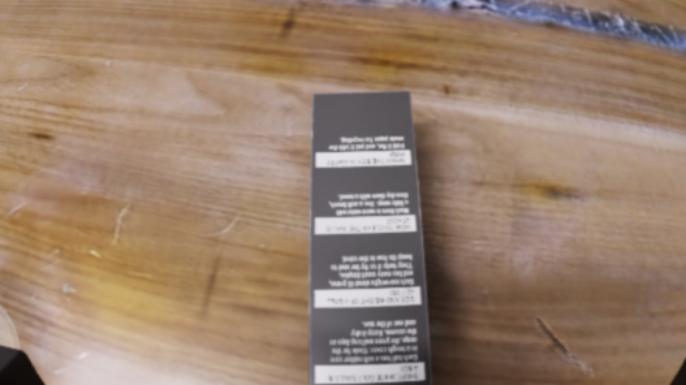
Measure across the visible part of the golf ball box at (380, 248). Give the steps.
Actual size ≈ 4.3 cm
Endpoints: (309, 248), (423, 248)
Size in the image = 423 - 309 = 114 px
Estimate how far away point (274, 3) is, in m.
0.299
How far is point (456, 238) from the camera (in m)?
0.224
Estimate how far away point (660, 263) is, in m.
0.211
